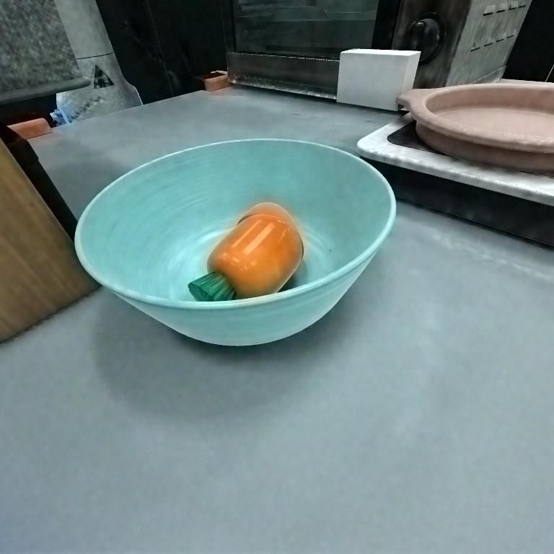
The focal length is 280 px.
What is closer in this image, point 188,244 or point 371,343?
point 371,343

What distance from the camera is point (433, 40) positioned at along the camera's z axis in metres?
0.276

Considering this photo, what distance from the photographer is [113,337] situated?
0.133 metres

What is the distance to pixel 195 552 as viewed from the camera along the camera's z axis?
79 millimetres

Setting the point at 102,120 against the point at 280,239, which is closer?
the point at 280,239

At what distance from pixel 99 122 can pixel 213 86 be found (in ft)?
0.692

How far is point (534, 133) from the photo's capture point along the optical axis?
0.189 metres

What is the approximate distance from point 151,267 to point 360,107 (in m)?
0.376

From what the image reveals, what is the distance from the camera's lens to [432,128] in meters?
0.172

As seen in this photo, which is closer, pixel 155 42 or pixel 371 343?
pixel 371 343

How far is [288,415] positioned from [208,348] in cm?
4.5

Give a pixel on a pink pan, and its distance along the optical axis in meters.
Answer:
(516, 138), 0.144 meters

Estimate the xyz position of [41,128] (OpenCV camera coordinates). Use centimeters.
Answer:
(-30.7, -19.4, 36.8)

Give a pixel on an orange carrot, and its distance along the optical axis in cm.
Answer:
(257, 270), 11.2 cm

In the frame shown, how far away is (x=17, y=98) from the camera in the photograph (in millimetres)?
110

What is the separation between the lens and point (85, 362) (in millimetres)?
124

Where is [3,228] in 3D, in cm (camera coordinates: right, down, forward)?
(-11.1, -2.0, 11.5)

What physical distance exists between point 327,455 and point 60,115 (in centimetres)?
69.4

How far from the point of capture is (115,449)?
9.9 centimetres
